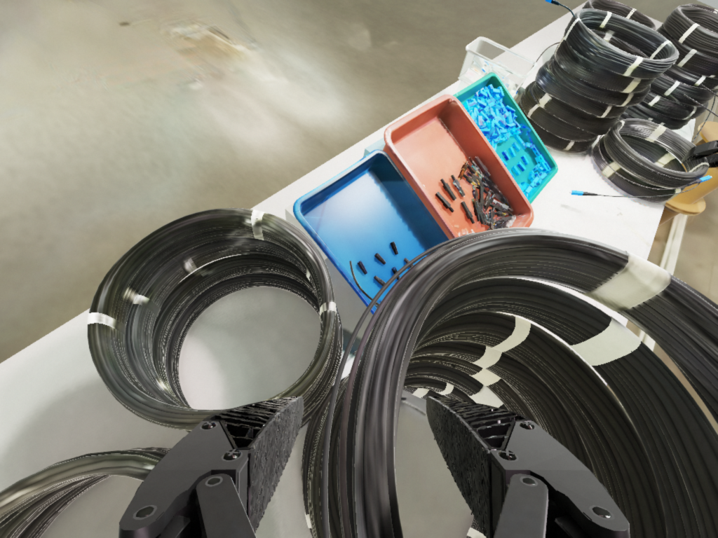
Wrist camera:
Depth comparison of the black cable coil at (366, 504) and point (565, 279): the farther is point (565, 279).
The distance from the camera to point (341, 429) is 0.133 m.
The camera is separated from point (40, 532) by 0.340 m.
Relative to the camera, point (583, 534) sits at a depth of 0.065 m.
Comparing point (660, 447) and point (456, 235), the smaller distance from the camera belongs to point (660, 447).
